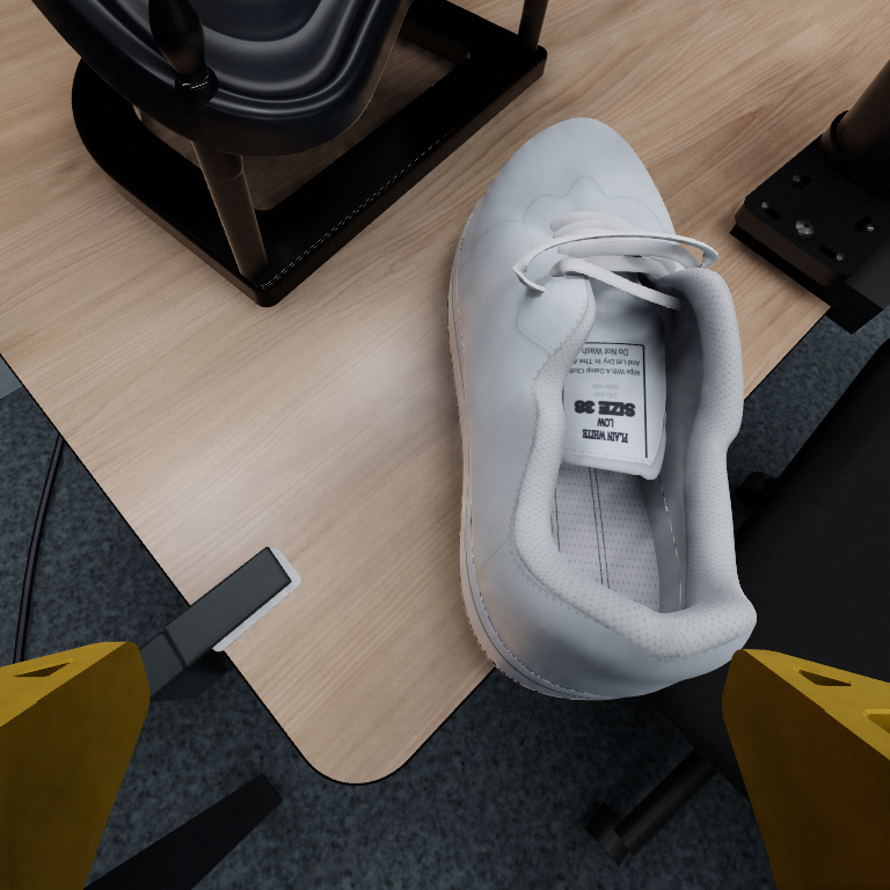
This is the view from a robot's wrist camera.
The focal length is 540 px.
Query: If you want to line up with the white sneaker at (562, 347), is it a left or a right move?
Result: From what I can see, right.
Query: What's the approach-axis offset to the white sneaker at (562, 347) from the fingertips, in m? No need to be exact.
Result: 0.09 m along the approach axis.
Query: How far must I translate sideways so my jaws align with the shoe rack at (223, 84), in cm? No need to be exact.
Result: 8 cm left, more or less.
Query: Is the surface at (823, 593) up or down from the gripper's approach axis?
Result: The gripper should go down.
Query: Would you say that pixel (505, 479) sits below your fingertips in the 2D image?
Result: No.
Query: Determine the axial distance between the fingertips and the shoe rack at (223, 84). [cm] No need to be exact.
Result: Something like 17 cm.
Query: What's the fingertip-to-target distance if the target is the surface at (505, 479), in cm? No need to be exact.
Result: The gap is 9 cm.
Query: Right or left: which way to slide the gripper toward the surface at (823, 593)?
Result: It's right for the surface at (823, 593).
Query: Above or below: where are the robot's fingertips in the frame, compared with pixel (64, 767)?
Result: In the frame, the robot's fingertips are above pixel (64, 767).
